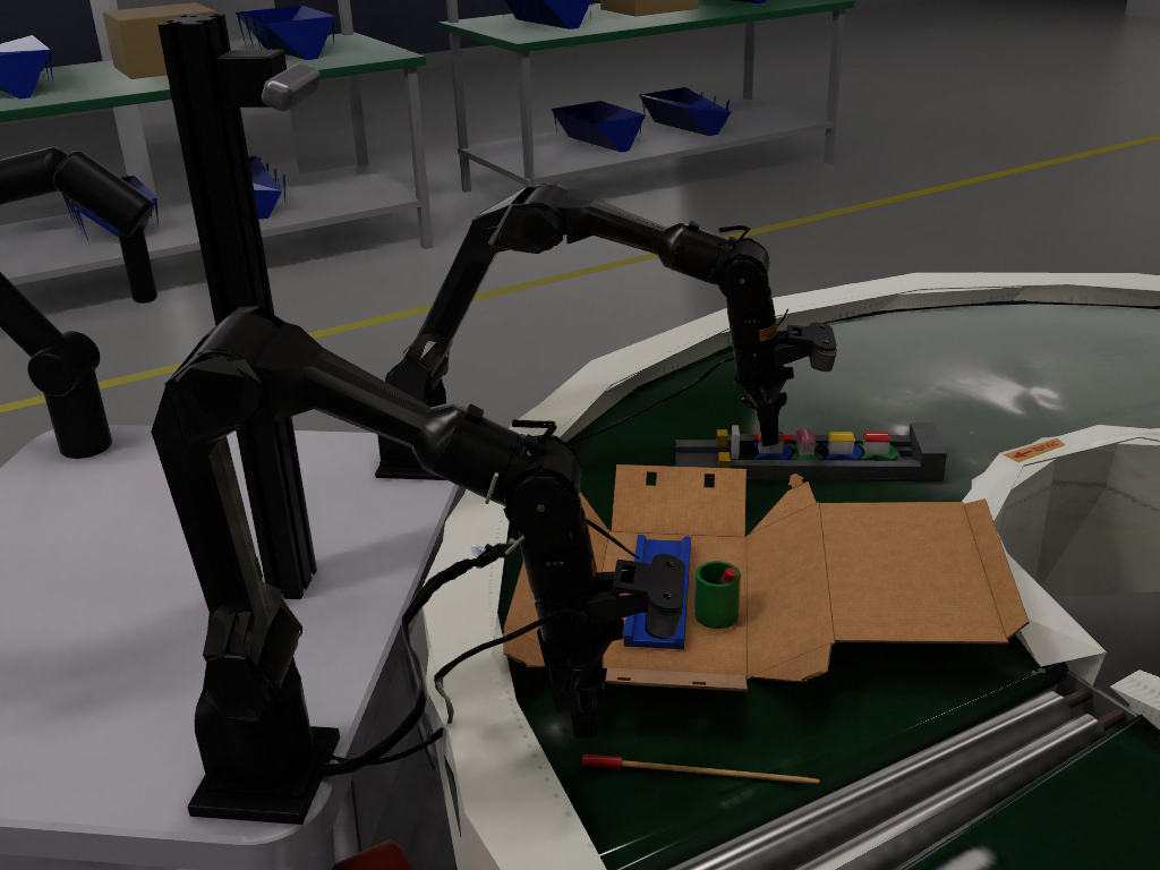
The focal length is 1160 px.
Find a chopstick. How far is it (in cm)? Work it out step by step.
Pixel: (612, 762)
Opposite edges: (582, 759), (818, 781)
Size in the image = sqrt((818 - 582)^2 + (781 - 759)^2) = 237 px
True size: about 20.9 cm
Distance from the camera = focal length * true size / size in the image = 1160 * 20.9 / 237 = 102.3 cm
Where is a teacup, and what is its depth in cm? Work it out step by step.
Pixel: (725, 600)
Opposite edges: (717, 561), (717, 628)
Size in the image = 628 - 561 = 67 px
True size: about 7.1 cm
Distance from the camera = focal length * true size / size in the image = 1160 * 7.1 / 67 = 122.9 cm
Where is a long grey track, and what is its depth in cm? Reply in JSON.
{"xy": [923, 443], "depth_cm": 147.5}
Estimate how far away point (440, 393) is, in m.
1.561
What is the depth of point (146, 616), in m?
1.311
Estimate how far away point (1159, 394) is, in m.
1.671
